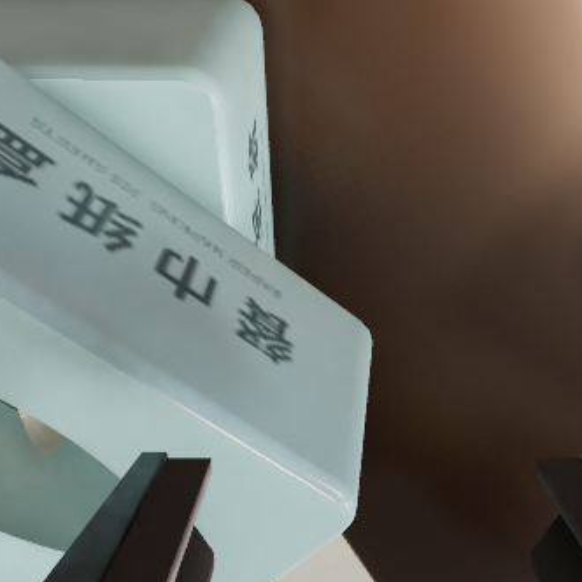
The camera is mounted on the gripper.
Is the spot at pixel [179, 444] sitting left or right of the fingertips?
left

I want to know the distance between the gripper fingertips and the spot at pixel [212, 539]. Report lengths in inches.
2.6 inches

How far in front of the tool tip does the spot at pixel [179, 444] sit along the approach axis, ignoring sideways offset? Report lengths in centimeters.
3.4 centimeters

